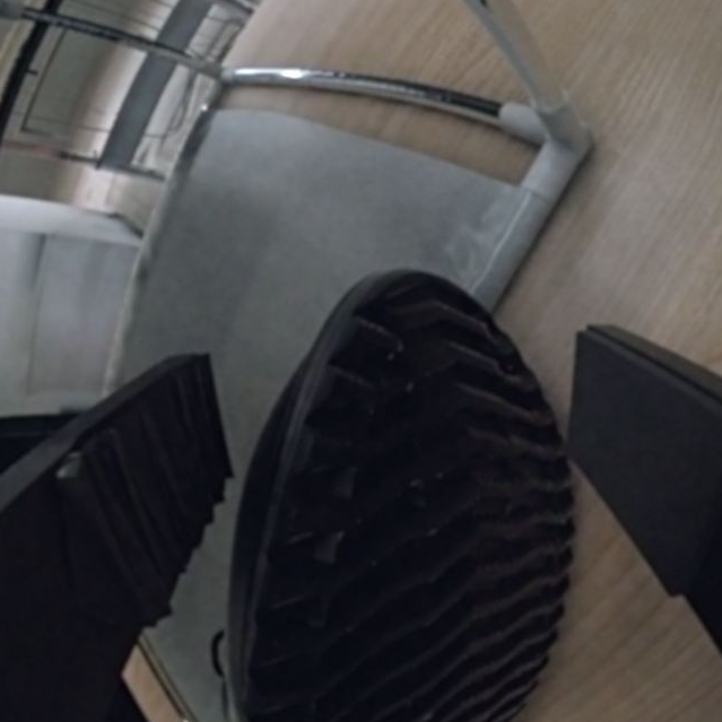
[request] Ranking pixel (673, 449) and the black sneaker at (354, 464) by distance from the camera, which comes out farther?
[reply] black sneaker at (354, 464)
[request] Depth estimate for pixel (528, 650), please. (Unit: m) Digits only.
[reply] 0.099
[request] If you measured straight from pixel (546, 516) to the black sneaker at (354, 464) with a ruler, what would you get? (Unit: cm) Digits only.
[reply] 6.2
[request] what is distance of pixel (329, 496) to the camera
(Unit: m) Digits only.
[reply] 0.065
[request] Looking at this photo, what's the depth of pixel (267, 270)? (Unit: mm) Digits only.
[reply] 206
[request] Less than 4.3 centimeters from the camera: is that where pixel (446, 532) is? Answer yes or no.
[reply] no
